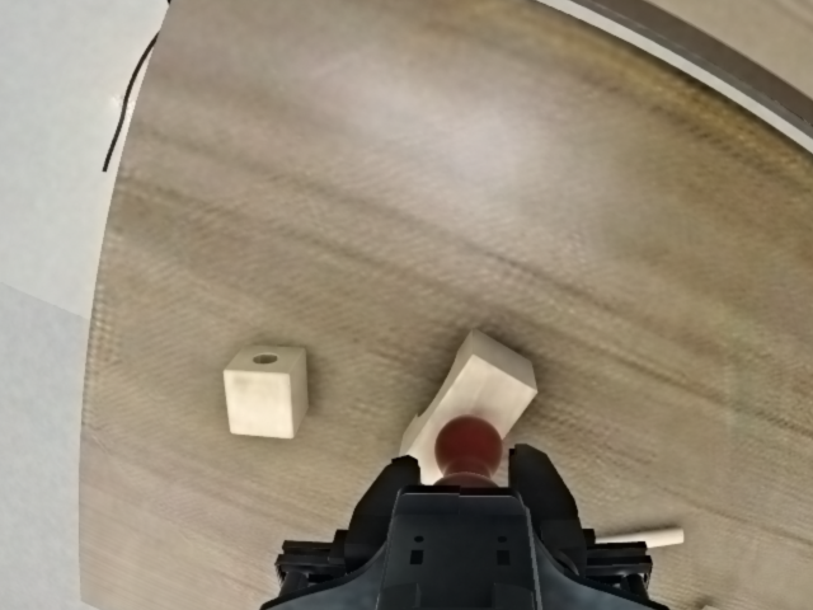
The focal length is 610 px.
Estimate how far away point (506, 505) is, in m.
0.120
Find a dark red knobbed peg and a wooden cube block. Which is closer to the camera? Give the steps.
Dark red knobbed peg: at (456, 460), depth ≈ 20.1 cm
Wooden cube block: at (263, 370), depth ≈ 22.9 cm
Depths: 20.1 < 22.9
Answer: dark red knobbed peg
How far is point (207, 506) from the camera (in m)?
0.292
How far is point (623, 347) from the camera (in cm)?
25.4
